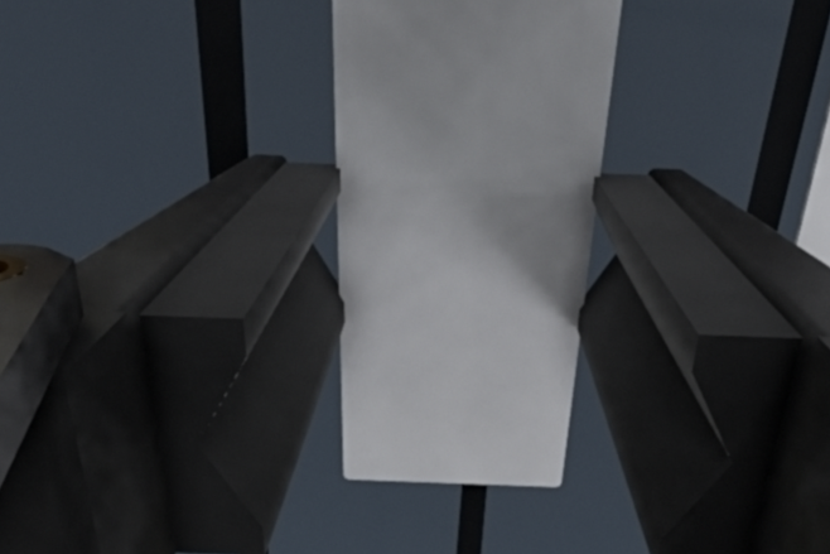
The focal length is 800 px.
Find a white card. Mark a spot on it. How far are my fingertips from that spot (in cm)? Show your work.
Where the fingertips would meet: at (464, 247), depth ≈ 11.0 cm
White card: at (506, 170), depth ≈ 10.3 cm
Forward = object depth - fingertip depth = 10.3 - 11.0 = -0.7 cm
Right of the fingertips ≈ 0.5 cm
Down from the fingertips ≈ -0.9 cm
Straight-line distance = √(forward² + right² + down²) = √((-0.7)² + 0.5² + (-0.9)²) = 1.2 cm
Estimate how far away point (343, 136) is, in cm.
10.1
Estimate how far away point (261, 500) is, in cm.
6.8
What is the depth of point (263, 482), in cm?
6.9
